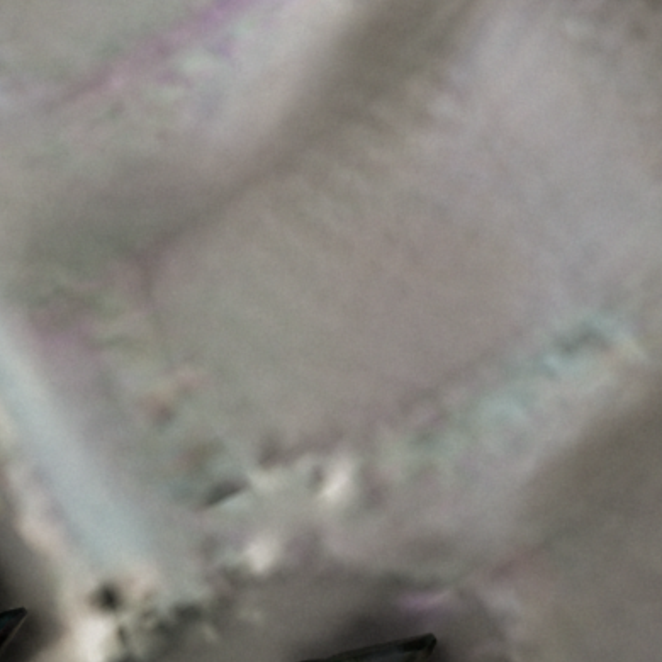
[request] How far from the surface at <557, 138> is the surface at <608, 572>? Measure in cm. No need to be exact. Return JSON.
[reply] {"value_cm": 5}
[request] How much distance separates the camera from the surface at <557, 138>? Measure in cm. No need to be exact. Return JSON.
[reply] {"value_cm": 14}
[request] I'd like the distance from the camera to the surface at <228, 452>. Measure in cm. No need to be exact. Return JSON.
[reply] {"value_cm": 14}
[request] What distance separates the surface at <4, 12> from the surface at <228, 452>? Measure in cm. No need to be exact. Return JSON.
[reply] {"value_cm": 6}
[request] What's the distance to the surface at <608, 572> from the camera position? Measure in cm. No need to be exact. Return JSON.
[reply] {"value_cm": 14}
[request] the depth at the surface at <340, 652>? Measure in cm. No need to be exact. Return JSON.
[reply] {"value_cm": 13}
